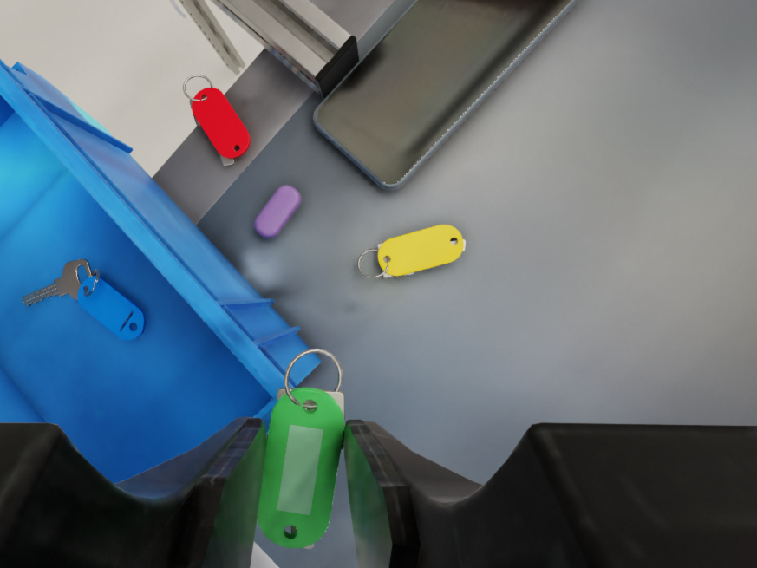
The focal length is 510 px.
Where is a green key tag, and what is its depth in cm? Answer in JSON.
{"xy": [307, 497], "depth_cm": 15.1}
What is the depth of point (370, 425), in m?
0.142
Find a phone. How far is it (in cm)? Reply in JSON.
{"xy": [393, 96], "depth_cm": 28.9}
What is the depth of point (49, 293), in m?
0.323
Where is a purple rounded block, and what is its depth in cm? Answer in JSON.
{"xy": [268, 223], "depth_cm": 29.8}
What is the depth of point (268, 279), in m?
0.306
